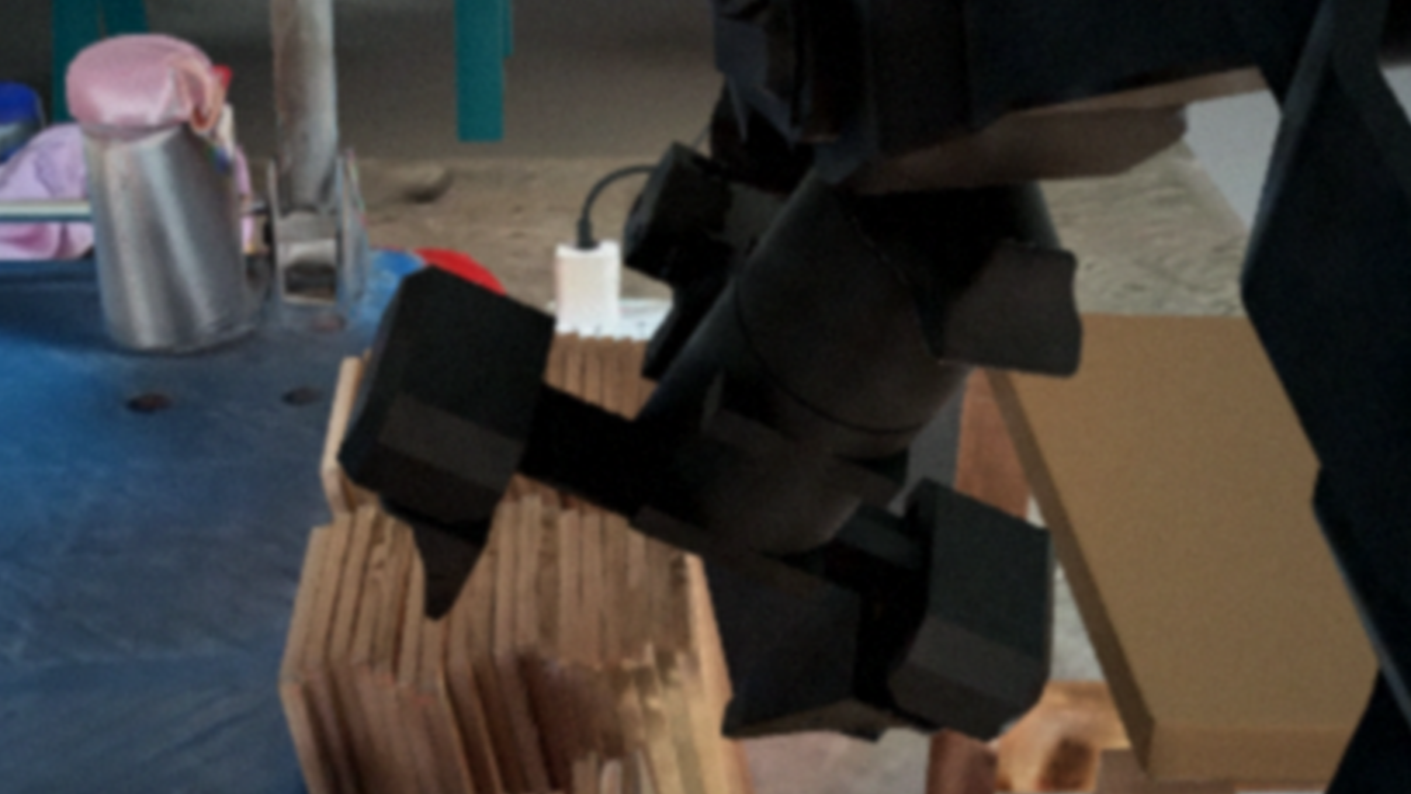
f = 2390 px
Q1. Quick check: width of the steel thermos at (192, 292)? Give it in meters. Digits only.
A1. 0.071

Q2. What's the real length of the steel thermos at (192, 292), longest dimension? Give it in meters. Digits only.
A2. 0.113

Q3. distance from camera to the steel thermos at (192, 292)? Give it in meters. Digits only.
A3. 1.145

